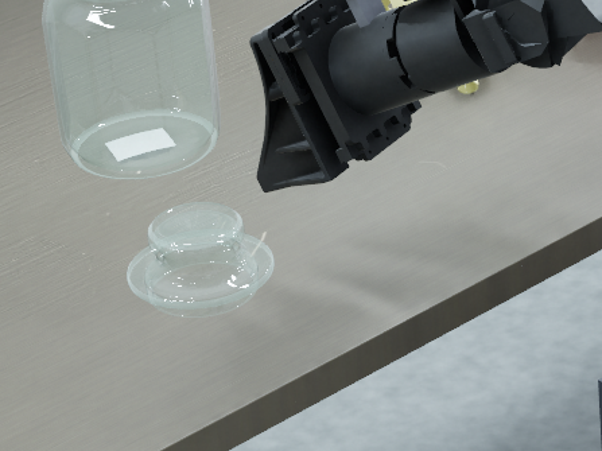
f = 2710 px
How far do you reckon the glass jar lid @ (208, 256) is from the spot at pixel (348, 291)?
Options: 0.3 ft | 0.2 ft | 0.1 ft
0.3 ft
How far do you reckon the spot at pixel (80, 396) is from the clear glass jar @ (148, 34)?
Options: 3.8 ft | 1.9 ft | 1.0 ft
1.0 ft
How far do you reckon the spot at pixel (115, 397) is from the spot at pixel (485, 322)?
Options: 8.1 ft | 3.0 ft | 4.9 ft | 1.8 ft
4.9 ft
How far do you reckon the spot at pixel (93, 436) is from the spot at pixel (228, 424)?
0.3 ft
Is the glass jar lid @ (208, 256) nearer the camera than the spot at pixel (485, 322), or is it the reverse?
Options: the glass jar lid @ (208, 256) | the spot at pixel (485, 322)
the glass jar lid @ (208, 256)
